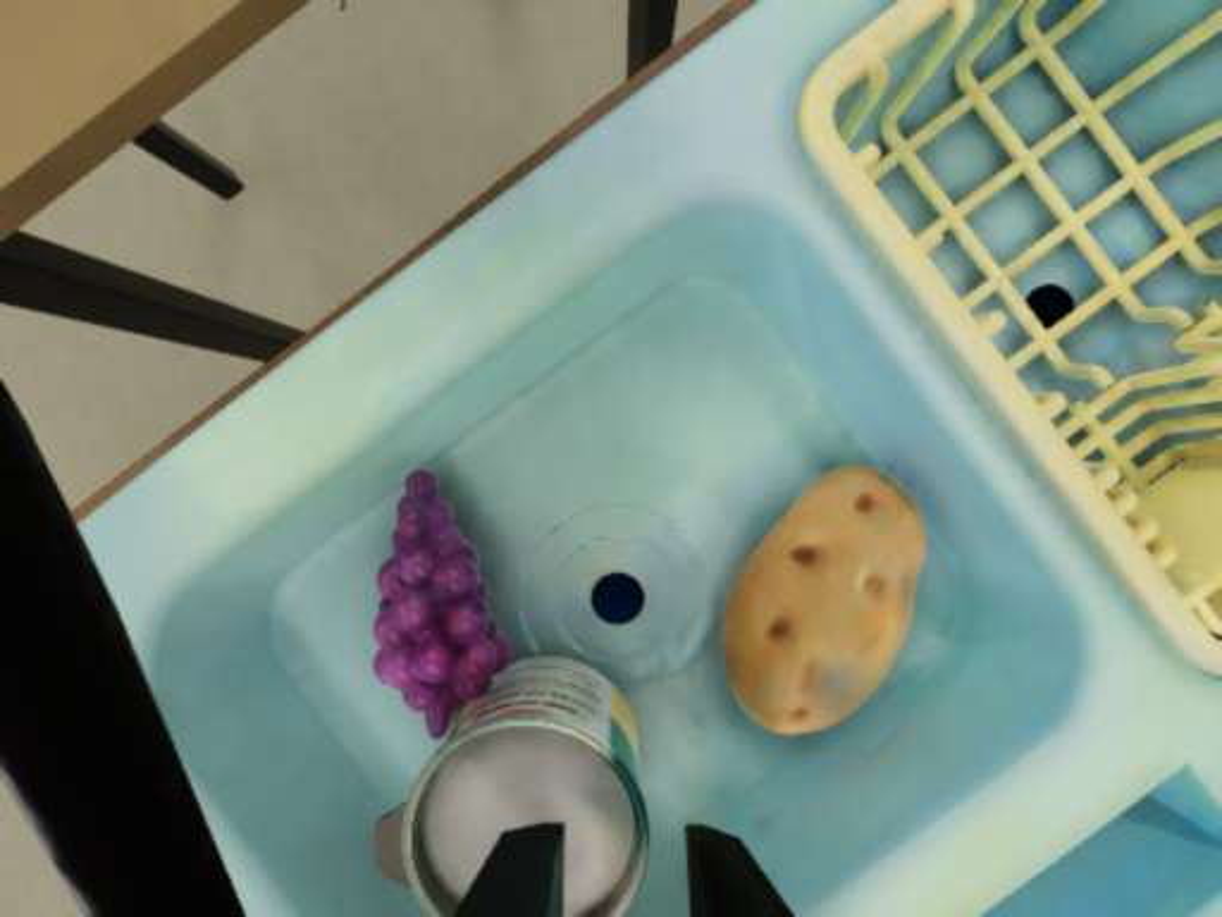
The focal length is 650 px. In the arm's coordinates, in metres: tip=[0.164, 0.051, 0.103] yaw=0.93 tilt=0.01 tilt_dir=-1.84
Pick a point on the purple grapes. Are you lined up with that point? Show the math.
Purple grapes: at (428, 626)
Going straight down, the gripper lands at: (625, 829)
Gap right in the picture ≈ -0.056 m
Gap up in the picture ≈ 0.052 m
Picture right, in the arm's axes = (cos(yaw), sin(yaw)) = (cos(0.93), sin(0.93)) = (0.598, 0.802)
Picture up, in the arm's axes = (-sin(yaw), cos(yaw)) = (-0.802, 0.598)
Move = gap right × picture right + gap up × picture up = -0.056 × (0.598, 0.802) + 0.052 × (-0.802, 0.598) = (-0.075, -0.014) m
Target = tip + move = (0.164, 0.051) + (-0.075, -0.014) = (0.089, 0.037) m
Distance to move = √((-0.075)² + (-0.014)²) = 0.076 m
Lined up (within 0.02 m)? 0.076 ≥ 0.02, so no
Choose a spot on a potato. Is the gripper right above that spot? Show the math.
Potato: at (869, 552)
Going straight down, the gripper lands at: (625, 829)
Gap right in the picture ≈ 0.068 m
Gap up in the picture ≈ 0.072 m
Picture right, in the arm's axes = (cos(yaw), sin(yaw)) = (cos(0.93), sin(0.93)) = (0.598, 0.802)
Picture up, in the arm's axes = (-sin(yaw), cos(yaw)) = (-0.802, 0.598)
Move = gap right × picture right + gap up × picture up = 0.068 × (0.598, 0.802) + 0.072 × (-0.802, 0.598) = (-0.017, 0.098) m
Target = tip + move = (0.164, 0.051) + (-0.017, 0.098) = (0.147, 0.149) m
Distance to move = √((-0.017)² + 0.098²) = 0.099 m
Lined up (within 0.02 m)? 0.099 ≥ 0.02, so no
